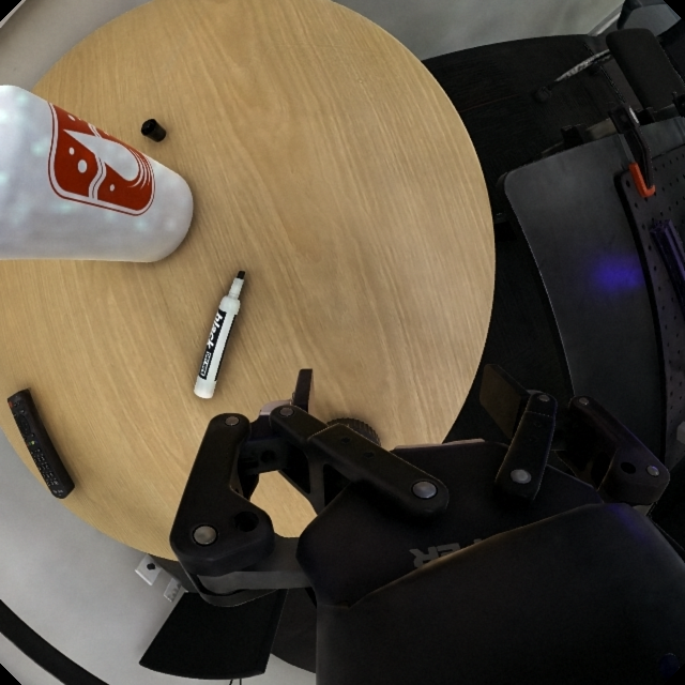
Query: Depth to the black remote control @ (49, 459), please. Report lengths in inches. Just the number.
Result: 11
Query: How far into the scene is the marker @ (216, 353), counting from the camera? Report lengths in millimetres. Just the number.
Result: 263
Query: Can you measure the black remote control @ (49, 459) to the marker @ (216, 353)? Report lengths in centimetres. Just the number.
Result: 32
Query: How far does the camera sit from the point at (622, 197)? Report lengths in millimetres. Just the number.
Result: 232
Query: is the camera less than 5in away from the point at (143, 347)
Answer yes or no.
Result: No
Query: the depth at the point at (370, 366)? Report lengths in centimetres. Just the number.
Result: 28
